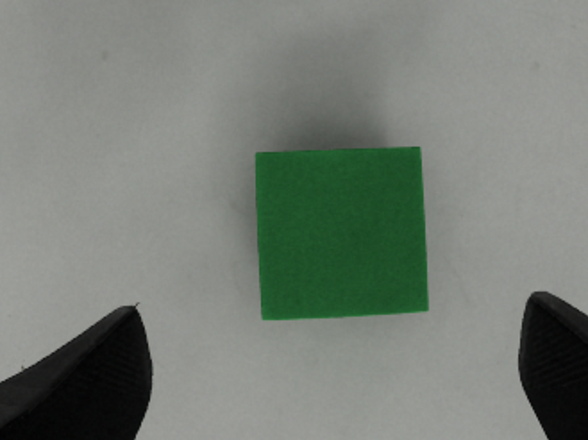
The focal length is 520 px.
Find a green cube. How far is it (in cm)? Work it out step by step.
Pixel: (329, 267)
Edge pixels: (338, 148), (344, 316)
Span in pixels = sqrt((344 - 338)^2 + (316 - 148)^2) = 168 px
True span ≈ 5.0 cm
Distance from the camera = focal length * true span / span in pixels = 520 * 5.0 / 168 = 15.5 cm
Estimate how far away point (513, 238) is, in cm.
20.8
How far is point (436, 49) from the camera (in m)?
0.211
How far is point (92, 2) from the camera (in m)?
0.204
